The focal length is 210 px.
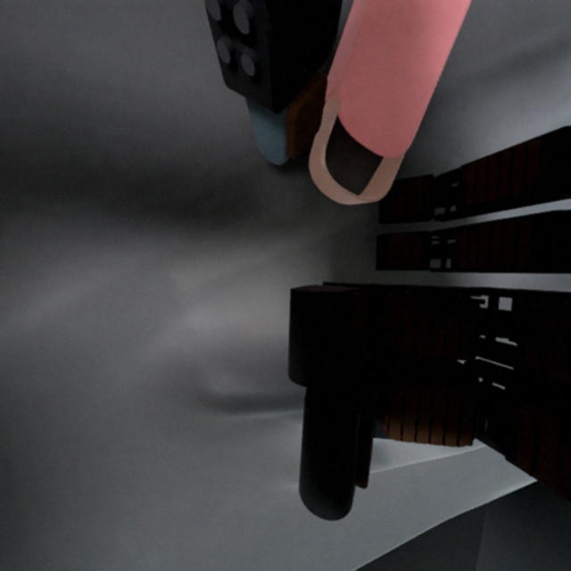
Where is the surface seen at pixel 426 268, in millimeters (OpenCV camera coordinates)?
(70, -9, 106)

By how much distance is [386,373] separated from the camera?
61 mm

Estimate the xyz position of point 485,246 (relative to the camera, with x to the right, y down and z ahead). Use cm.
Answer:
(7.9, -1.5, 8.4)

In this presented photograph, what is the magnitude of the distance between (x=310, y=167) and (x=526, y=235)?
0.083 metres

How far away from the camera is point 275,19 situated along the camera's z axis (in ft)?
0.140

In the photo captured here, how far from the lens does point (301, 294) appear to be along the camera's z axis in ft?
0.140

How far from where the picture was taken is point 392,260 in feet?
0.359

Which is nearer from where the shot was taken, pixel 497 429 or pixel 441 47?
pixel 497 429

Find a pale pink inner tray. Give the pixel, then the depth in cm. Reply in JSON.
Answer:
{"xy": [382, 176], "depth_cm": 10.2}

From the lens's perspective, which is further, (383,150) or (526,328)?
(383,150)

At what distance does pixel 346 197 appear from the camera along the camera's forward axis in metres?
0.096

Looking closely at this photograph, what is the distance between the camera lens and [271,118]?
6.6 cm

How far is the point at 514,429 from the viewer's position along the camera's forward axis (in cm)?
5.4

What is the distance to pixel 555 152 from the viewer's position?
0.227ft

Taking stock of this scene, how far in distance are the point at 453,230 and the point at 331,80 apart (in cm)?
8.5

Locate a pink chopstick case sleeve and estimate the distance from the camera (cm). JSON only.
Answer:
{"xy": [407, 49], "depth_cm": 8.1}

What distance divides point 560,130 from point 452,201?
3.5cm

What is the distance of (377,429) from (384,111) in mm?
114
